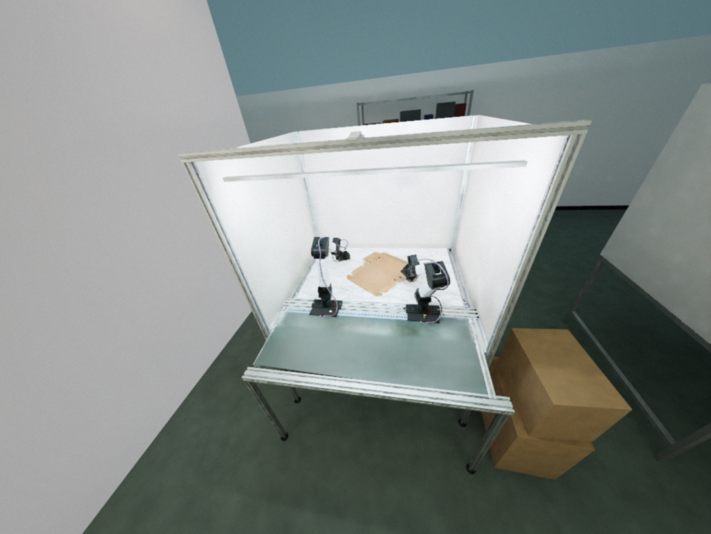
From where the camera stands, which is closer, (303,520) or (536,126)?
(536,126)

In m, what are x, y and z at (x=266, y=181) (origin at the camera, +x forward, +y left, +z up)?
(1.357, 0.522, 0.502)

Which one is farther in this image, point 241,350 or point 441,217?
point 241,350

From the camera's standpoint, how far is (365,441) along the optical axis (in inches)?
61.46

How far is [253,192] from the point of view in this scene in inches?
48.76

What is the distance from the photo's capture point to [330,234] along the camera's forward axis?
2138 mm

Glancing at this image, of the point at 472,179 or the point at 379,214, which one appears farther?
the point at 379,214

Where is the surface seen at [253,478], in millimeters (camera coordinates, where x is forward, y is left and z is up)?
(1453, 642, -1322)

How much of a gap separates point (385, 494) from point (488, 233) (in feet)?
5.234

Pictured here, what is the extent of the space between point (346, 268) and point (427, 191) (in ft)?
2.843

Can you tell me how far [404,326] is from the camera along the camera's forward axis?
4.378 feet

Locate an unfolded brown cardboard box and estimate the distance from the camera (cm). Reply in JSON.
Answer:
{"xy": [379, 277], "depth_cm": 170.8}

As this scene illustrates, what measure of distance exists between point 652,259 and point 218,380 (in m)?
3.237

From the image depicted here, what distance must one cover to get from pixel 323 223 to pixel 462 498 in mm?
2059

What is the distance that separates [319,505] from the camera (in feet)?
4.347

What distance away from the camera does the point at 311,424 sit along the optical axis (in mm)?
1673

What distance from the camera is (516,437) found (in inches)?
45.14

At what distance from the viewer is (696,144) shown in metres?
1.220
